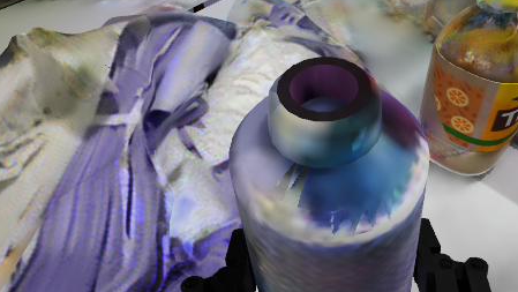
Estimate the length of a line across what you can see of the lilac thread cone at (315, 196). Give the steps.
Physical size ≈ 4.7 cm
Edges: (236, 203), (425, 187)
Size in pixels = √((425 − 236)² + (203 − 187)²) = 190 px
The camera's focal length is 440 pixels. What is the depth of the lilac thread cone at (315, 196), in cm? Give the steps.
Distance from the camera = focal length × physical size / size in pixels = 440 × 4.7 / 190 = 10.9 cm
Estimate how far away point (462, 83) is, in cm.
37.0
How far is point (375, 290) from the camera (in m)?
0.124
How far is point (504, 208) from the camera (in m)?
0.420
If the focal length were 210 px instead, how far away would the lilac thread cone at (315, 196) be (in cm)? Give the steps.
Distance from the camera = focal length × physical size / size in pixels = 210 × 4.7 / 190 = 5.2 cm
